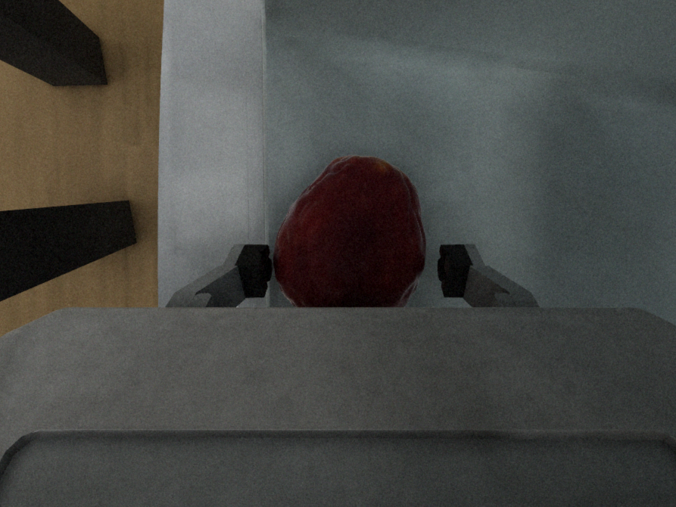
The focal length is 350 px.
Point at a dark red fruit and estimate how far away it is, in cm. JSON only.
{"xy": [366, 197], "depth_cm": 13.9}
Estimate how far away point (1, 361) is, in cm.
8.9
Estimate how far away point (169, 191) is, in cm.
22.1
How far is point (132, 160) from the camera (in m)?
1.108
